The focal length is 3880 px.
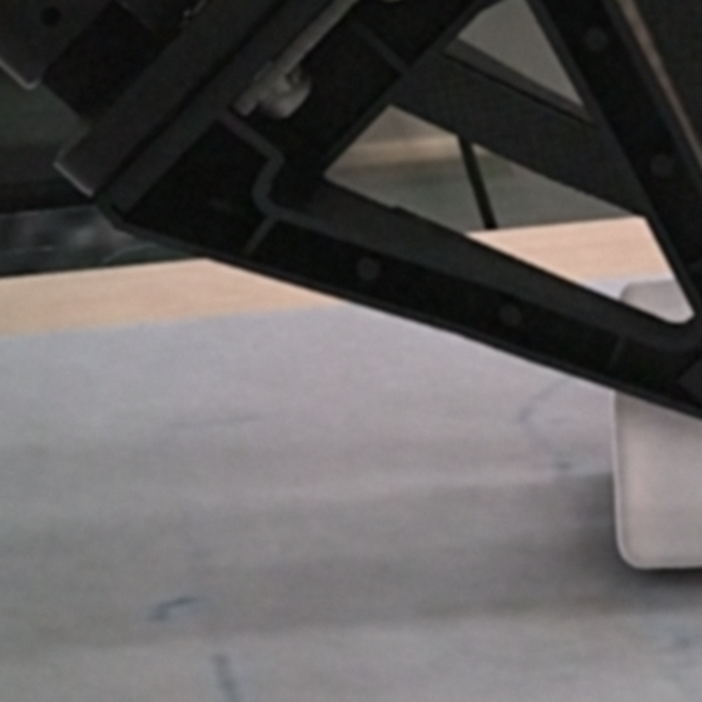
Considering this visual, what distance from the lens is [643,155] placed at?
1.492 feet

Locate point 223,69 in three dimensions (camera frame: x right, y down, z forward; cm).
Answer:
(-1.4, -3.2, 43.4)

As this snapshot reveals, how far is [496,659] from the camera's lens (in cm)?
47.1

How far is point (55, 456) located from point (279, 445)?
1.25 inches

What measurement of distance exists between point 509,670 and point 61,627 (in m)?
0.060

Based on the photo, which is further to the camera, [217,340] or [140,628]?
[217,340]

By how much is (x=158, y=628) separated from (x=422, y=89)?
0.297ft

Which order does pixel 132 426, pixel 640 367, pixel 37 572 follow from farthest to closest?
pixel 132 426
pixel 37 572
pixel 640 367

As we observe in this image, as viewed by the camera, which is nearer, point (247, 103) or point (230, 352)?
point (247, 103)

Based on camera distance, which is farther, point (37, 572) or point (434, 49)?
point (37, 572)

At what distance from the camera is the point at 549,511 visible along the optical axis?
0.517 m

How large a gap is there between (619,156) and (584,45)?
0.55 inches

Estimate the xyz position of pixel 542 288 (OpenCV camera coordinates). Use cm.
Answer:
(2.3, -0.7, 45.7)

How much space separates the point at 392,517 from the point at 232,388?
6.1 cm

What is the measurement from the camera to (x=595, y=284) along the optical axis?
0.609 meters

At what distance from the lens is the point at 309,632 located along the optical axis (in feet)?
1.583

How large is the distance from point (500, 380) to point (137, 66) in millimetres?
133

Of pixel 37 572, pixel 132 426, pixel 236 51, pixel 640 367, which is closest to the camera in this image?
pixel 236 51

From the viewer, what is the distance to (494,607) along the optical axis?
48.6 centimetres

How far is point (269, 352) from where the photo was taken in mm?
587

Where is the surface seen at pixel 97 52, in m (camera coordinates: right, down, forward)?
(-0.030, -0.035, 0.461)

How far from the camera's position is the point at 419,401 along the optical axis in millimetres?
562

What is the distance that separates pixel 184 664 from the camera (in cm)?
47.6
